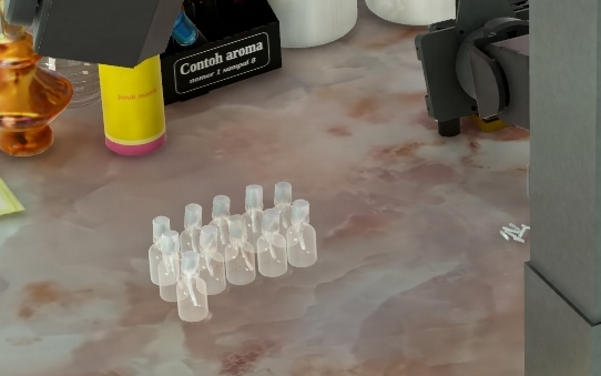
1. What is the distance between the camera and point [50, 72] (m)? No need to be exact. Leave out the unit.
2.1
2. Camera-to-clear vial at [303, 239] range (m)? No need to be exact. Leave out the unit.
1.9
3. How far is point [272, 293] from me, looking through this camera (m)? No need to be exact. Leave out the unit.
1.9
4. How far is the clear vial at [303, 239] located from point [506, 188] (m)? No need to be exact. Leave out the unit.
0.2
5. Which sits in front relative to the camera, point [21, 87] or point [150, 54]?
point [150, 54]
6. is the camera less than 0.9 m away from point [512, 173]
Nope
